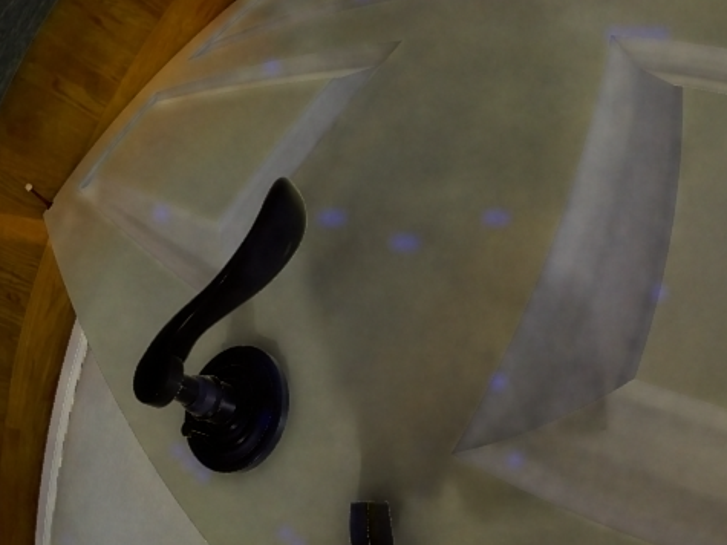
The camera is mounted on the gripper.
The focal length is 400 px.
Operator: Say whether I should move up or down, in my camera's view, to point at the point at x=155, y=308. Format: JSON
Robot: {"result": "up"}
Operator: My hand camera: how far up or down to the point at x=646, y=114 from my aim? I need it in inches. Roughly is fine. Format: JSON Use signs: + is down.
Robot: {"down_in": -7}
Operator: sideways offset the point at x=638, y=259 vs gripper
I need it in inches. Roughly is fine. Format: JSON Positive means right.
Robot: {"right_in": 4}
Operator: is the point at x=155, y=308 more right than the gripper fingers
Format: JSON
Robot: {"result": false}
Operator: The point at x=646, y=114 sideways from the fingers: how far? I need it in inches. Roughly is fine. Format: JSON Positive means right.
Robot: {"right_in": 6}
Operator: Compute the up-down displacement of the point at x=638, y=259 from the gripper's pointing axis in the gripper frame. I need it in inches. Roughly is fine. Format: JSON Use signs: + is down.
Robot: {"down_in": -4}
